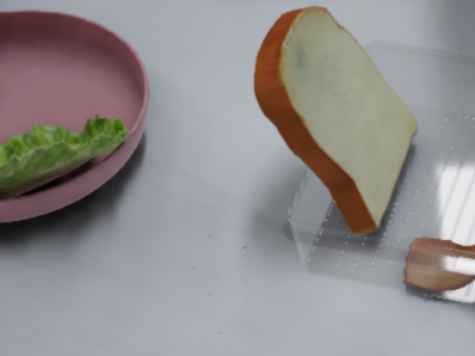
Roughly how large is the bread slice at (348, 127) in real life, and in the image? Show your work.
Real size ≈ 13.5 cm
Endpoints: (272, 27), (393, 187)
Size in the image = √((393 - 272)² + (187 - 27)²) = 201 px
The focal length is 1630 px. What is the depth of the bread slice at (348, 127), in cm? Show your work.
Depth = focal length · real size / size in the image = 1630 · 13.5 / 201 = 109.5 cm
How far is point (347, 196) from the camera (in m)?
1.06
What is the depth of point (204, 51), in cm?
122.5
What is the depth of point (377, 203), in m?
1.07
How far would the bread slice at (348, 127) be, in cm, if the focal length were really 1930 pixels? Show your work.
Depth = focal length · real size / size in the image = 1930 · 13.5 / 201 = 129.6 cm
